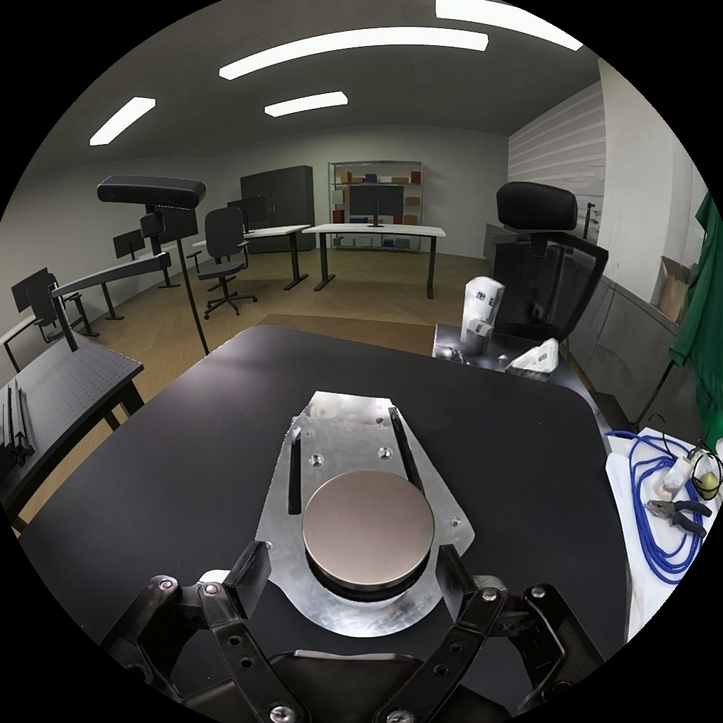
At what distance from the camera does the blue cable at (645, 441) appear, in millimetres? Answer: about 265 mm
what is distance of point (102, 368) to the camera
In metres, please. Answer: about 0.398 m
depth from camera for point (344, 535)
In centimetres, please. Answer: about 8.9 cm
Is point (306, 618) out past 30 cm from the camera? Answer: no
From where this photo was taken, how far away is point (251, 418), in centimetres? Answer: about 33.1 cm
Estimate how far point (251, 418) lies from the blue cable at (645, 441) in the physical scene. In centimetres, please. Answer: about 66.3 cm
